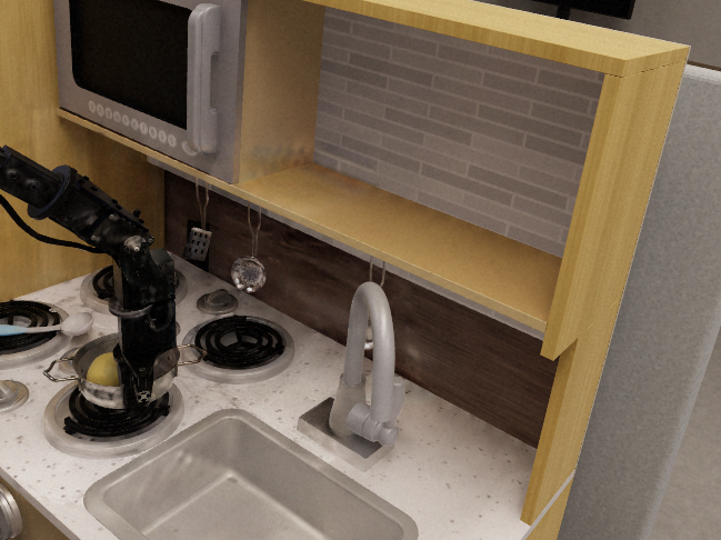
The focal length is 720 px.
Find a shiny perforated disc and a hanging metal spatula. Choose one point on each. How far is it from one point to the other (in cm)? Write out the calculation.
Shiny perforated disc: pixel (257, 263), depth ~ 91.5 cm
Hanging metal spatula: pixel (190, 238), depth ~ 96.0 cm
Difference across the image ~ 10.4 cm
Depth difference = 96.0 - 91.5 = 4.5 cm
Distance = sqrt(difference across the image**2 + depth difference**2) = sqrt(10.4**2 + 4.5**2) = 11.3 cm
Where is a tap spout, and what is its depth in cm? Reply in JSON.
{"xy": [372, 296], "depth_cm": 63.3}
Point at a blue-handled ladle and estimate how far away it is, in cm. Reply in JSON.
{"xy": [73, 326], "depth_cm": 85.2}
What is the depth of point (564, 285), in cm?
54.5
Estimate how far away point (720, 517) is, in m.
1.588
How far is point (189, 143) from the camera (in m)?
0.718
